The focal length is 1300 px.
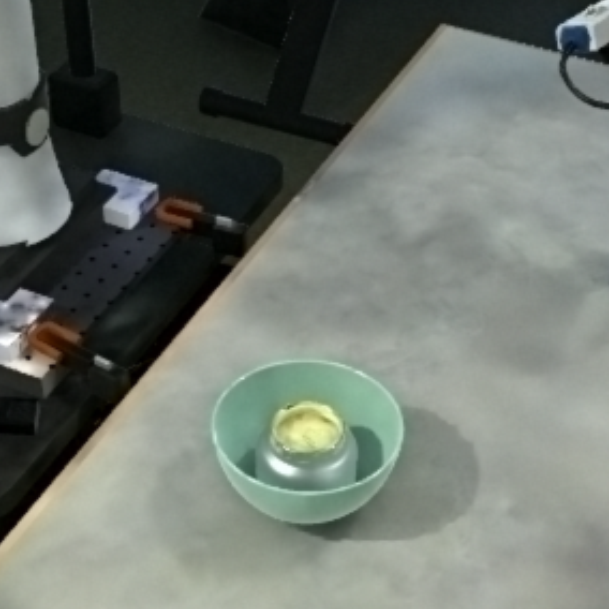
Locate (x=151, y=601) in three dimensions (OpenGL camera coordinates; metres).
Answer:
(-0.116, -0.224, -0.966)

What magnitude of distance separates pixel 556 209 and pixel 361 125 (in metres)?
0.255

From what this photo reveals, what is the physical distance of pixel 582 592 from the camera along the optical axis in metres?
0.980

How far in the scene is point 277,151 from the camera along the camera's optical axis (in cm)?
284.1

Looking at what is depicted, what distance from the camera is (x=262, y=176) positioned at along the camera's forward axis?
1.453 meters

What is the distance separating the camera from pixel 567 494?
106.0 cm

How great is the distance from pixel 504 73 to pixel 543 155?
7.09 inches

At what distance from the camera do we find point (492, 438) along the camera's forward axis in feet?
3.639

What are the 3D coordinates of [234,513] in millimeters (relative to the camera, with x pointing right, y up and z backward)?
(-56, -168, -1036)

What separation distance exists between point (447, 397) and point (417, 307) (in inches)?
5.00

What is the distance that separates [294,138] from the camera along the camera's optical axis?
2.883 meters

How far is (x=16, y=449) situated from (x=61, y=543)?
0.460 feet

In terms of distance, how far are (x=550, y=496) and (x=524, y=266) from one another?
0.311 metres

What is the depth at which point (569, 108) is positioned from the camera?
1539 mm

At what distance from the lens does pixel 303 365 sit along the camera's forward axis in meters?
1.071

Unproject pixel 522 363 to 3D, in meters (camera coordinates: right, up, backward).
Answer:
(0.201, -0.054, -1.186)

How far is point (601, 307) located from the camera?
49.30 inches
